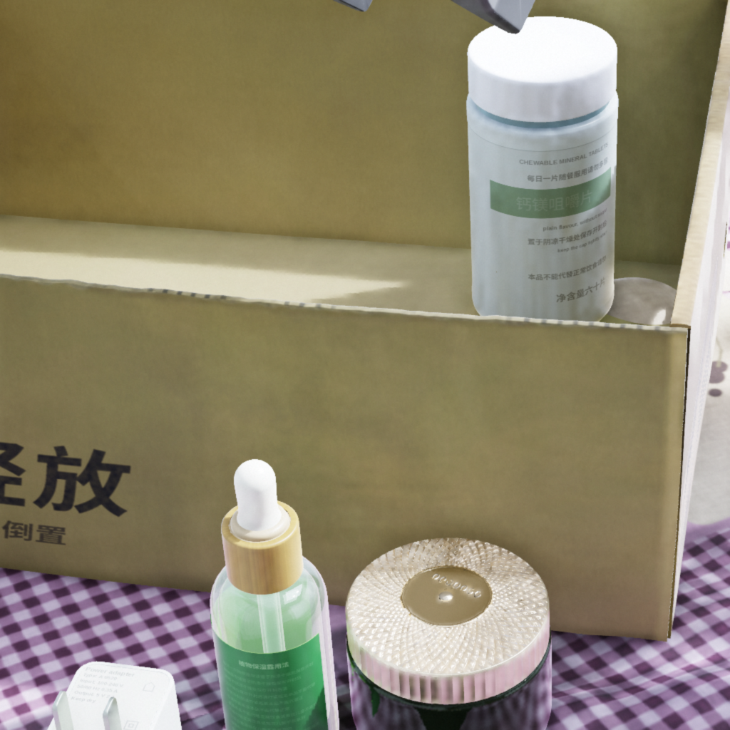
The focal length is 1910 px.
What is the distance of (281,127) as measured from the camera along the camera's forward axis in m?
0.71

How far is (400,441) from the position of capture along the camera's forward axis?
51.8cm

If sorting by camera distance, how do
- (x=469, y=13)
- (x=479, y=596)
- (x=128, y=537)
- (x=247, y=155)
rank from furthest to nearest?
(x=247, y=155) > (x=469, y=13) > (x=128, y=537) > (x=479, y=596)

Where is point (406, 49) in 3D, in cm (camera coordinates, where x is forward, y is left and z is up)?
(68.1, -1.5, 11.3)

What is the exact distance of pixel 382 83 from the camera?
0.69 meters

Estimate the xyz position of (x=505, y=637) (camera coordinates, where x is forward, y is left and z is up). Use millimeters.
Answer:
(487, -36, -70)

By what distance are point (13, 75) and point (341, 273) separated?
0.15 m

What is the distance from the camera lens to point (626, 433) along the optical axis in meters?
0.50

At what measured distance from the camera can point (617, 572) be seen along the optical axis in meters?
0.53

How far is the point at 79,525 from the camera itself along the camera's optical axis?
1.856 feet

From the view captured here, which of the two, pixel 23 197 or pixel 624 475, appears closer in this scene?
pixel 624 475

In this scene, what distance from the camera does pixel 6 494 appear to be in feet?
1.85

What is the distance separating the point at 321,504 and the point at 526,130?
15.4cm

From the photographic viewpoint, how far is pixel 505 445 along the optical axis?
51.2 cm

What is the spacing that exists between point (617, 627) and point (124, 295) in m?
0.17

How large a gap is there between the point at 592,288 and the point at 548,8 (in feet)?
0.32

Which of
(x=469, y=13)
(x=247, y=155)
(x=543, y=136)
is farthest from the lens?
(x=247, y=155)

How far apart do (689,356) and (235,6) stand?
0.893 feet

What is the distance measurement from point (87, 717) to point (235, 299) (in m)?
0.11

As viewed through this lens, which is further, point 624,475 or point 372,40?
point 372,40

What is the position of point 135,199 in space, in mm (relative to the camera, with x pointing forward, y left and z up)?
(741, 89, 64)

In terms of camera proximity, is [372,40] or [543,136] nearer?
[543,136]

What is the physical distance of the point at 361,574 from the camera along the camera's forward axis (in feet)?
1.68
